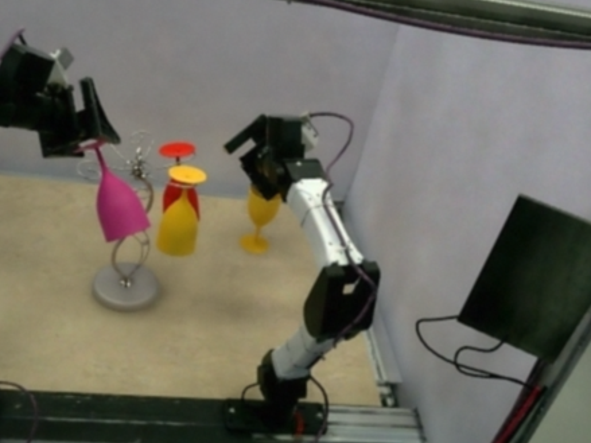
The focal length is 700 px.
Operator: Camera-to-pixel [107, 248] range in metres?
Robot: 1.67 metres
Operator: Would you say the silver wine glass rack at pixel [127, 296] is behind the pink wine glass at pixel [120, 202], depth-wise, from the camera's view? Yes or no?
Robot: yes
Operator: How far into the scene is the yellow wine glass at pixel [178, 214], counting from the camera in metres?
Robot: 1.39 metres
Operator: Depth ordering question: pixel [496, 43] in front of pixel [209, 234] relative to the camera? Yes or no?
Robot: yes
Operator: camera to pixel [81, 391] longer than camera to pixel [401, 70]? Yes or no?
Robot: no
Operator: Pixel [3, 34] — depth in metres?
Robot: 1.64 metres
Operator: At what distance from the camera does pixel [354, 101] appear in metres?
Robot: 1.87 metres
